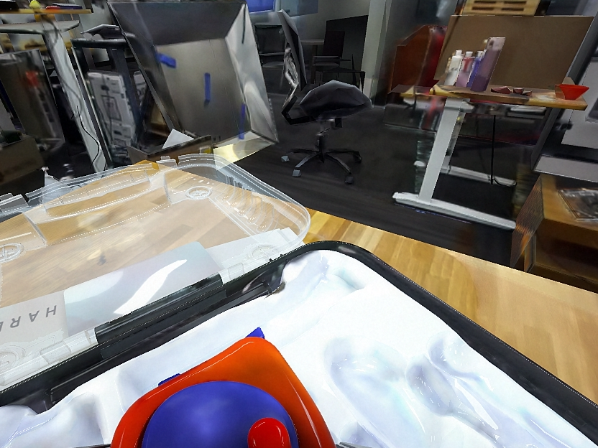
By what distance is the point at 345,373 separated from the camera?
6.44 inches

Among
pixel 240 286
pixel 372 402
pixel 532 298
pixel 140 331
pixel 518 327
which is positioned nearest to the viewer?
pixel 372 402

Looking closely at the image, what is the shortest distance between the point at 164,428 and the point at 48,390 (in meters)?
0.137

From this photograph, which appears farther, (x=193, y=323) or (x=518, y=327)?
(x=518, y=327)

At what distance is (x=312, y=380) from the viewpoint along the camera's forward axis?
14.3 centimetres

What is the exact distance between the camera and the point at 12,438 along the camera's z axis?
11.4 cm

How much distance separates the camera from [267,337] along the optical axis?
7.22 inches

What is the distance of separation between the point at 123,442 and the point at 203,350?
0.107 meters

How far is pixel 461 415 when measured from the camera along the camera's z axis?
0.144 m

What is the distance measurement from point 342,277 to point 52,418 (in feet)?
0.587

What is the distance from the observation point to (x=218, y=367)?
0.082m

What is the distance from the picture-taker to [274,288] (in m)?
0.233

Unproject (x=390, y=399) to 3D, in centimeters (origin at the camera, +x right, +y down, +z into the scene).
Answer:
(4.4, 8.8, 15.2)

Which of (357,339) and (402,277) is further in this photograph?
(402,277)

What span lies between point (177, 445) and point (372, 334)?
0.127 metres

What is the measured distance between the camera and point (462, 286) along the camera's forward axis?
1.394 feet

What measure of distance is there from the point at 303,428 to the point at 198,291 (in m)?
0.136

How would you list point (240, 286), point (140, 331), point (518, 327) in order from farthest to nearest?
1. point (518, 327)
2. point (240, 286)
3. point (140, 331)

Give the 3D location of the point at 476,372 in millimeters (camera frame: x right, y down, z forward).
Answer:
(90, 78, 164)

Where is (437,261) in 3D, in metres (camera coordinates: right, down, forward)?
(0.198, 0.060, 0.465)

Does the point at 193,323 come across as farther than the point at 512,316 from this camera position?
No

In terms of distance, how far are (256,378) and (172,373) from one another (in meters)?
0.106

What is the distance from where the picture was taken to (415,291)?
209 mm
